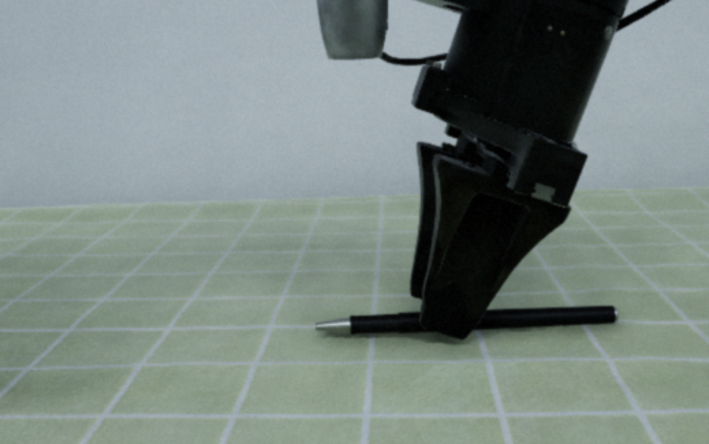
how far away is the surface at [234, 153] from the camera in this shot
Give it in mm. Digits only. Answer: 573
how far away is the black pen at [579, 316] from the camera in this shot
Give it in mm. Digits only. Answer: 316
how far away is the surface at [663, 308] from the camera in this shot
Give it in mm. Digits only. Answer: 335
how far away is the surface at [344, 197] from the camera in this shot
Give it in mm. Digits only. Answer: 568
